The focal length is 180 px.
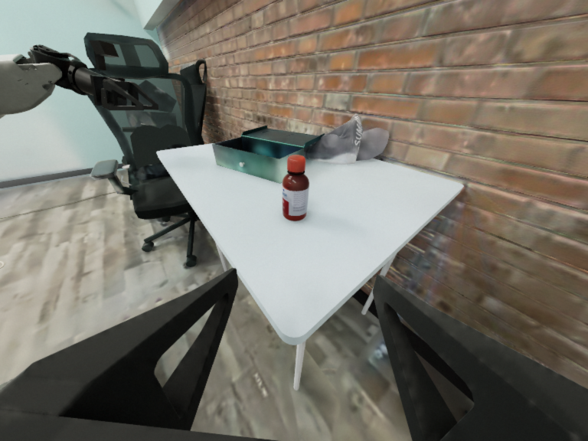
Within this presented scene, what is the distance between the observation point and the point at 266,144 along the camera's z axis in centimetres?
56.6

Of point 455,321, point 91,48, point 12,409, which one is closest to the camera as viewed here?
point 12,409

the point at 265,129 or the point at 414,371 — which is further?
the point at 265,129

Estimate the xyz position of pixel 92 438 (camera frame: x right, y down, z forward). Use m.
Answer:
(-0.035, 0.038, 0.032)

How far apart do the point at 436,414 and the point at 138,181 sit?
5.208 feet

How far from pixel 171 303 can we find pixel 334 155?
1.927 ft

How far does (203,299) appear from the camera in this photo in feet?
0.253

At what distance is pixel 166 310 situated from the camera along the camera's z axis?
0.064 m

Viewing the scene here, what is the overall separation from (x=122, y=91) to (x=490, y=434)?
0.731m

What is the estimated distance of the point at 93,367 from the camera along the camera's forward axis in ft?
0.137

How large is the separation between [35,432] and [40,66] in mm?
777

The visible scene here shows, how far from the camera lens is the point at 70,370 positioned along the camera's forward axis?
0.041 m

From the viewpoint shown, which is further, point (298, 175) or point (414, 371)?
point (298, 175)

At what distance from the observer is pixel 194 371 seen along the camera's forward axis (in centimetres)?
8.0

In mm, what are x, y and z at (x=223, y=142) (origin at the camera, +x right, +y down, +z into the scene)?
(-217, -238, 553)

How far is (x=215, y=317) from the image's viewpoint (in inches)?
3.75

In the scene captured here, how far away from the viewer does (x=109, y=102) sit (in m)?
0.459
